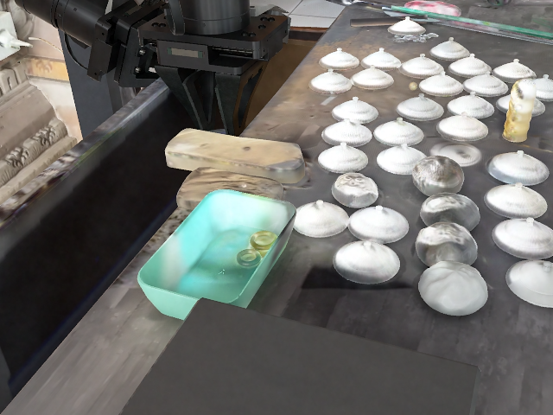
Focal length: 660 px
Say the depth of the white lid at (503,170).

357 mm.

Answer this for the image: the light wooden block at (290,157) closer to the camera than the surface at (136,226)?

Yes.

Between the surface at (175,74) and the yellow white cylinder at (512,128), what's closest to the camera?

The yellow white cylinder at (512,128).

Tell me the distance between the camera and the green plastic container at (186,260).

301 mm.

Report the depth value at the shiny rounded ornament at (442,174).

336 mm.

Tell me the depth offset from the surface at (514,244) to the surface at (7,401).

103 mm.

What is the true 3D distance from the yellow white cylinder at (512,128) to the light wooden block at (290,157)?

133 mm.

